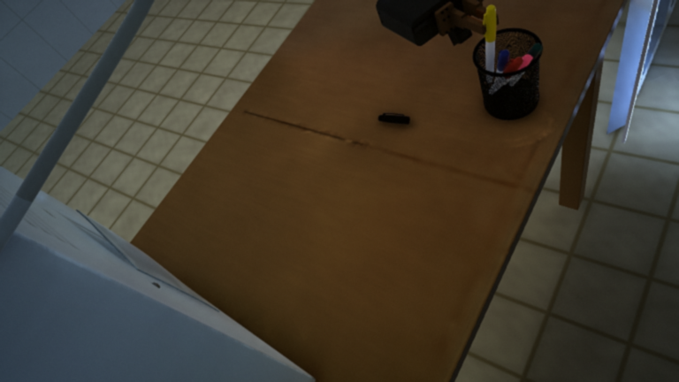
Which has the lower depth value, the long thin grey cylinder seen at x=106, y=66 or the spot at x=256, y=374? Answer in a sentence. The long thin grey cylinder seen at x=106, y=66 is nearer.
Which has the lower depth value, the yellow marker seen at x=491, y=66 or the spot at x=194, y=355? Answer in a sentence. The spot at x=194, y=355 is nearer.
Which has the lower depth value, the spot at x=173, y=285 or the black mesh pen holder seen at x=499, y=107? Answer in a sentence. The spot at x=173, y=285 is nearer.
Which has the lower depth value, the yellow cap seen at x=490, y=31 or the black cap seen at x=395, y=118? Answer in a sentence. The yellow cap is nearer.
